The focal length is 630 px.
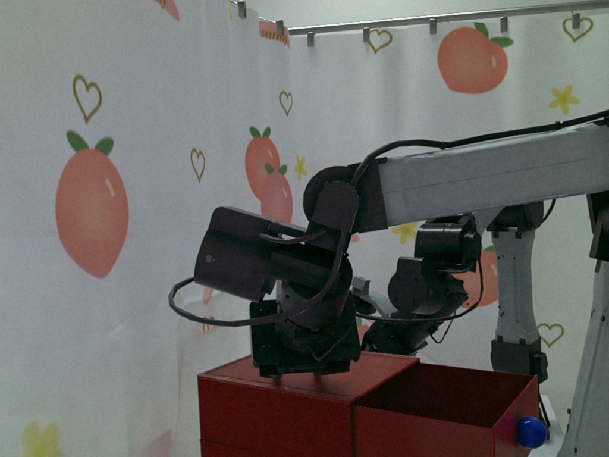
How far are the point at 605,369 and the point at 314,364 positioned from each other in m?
0.245

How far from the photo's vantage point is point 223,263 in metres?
0.513

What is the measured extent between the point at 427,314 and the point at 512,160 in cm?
40.7

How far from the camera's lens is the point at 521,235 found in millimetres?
1050

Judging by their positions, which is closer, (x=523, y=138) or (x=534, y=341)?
(x=523, y=138)

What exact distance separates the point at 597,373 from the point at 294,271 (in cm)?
25.4

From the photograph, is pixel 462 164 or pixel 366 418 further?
pixel 366 418

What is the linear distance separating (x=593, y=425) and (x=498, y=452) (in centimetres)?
8.0

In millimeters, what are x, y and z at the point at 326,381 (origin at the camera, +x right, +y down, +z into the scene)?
(22, 159, 653)

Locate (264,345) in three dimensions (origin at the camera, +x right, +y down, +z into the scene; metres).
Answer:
(-0.037, 0.109, 0.586)

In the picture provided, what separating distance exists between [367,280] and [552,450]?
0.420 m

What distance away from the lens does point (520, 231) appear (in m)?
1.046

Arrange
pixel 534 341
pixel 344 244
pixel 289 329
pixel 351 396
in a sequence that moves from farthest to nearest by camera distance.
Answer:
1. pixel 534 341
2. pixel 351 396
3. pixel 289 329
4. pixel 344 244

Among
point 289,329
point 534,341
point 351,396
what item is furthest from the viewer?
point 534,341

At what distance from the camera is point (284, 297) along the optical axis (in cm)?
52.8

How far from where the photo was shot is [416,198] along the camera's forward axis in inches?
19.62

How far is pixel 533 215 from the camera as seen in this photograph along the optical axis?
103.8 centimetres

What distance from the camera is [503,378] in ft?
2.267

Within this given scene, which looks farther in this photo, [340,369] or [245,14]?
[245,14]

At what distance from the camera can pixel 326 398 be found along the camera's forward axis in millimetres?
601

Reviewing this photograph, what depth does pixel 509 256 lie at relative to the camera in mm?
1067

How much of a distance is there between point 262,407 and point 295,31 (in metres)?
1.056

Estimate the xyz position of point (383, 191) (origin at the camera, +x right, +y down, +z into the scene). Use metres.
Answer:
(0.063, -0.029, 0.497)
